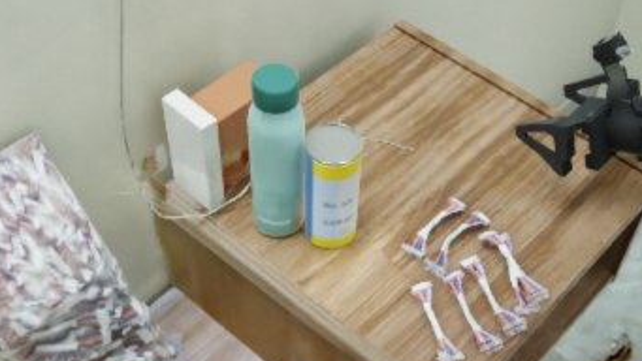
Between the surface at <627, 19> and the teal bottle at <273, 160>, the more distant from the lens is the surface at <627, 19>.
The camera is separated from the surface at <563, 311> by 46.4 in.
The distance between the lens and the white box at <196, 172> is 39.4 in.
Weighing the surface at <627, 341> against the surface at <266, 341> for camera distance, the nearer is the surface at <266, 341>.
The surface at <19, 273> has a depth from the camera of 34.8 in.
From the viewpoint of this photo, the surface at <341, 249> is 39.4 in away.
